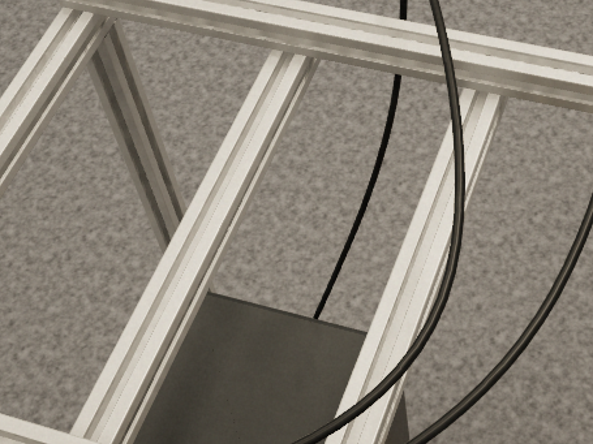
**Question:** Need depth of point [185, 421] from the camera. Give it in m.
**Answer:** 0.77 metres.

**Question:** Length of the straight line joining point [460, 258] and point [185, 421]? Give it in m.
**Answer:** 0.54 metres.

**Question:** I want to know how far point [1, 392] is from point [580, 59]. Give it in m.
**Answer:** 0.84 metres.

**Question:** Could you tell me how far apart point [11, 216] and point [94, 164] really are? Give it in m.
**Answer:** 0.11 metres.

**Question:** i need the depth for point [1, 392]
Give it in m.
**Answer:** 1.21 metres.

